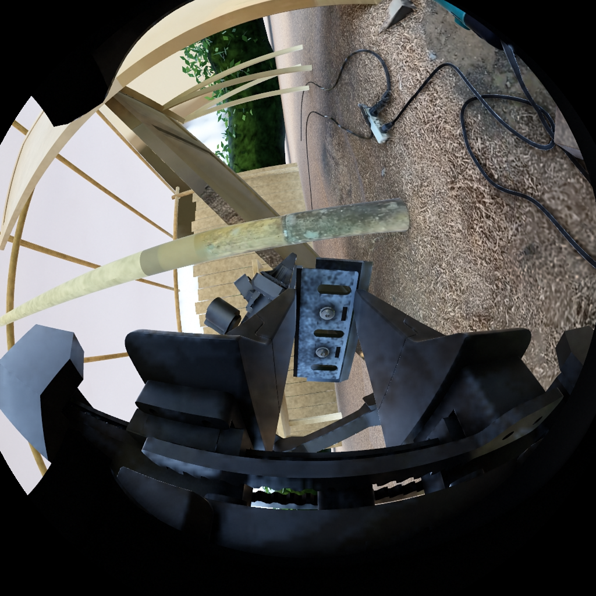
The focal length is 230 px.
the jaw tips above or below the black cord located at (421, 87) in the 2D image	below
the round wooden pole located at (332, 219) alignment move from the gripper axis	0.053 metres to the right, then 0.028 metres down
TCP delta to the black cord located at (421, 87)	0.192 metres to the right, then 0.257 metres up, then 0.291 metres forward
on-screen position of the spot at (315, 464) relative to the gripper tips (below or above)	below
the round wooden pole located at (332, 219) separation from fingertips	0.417 metres
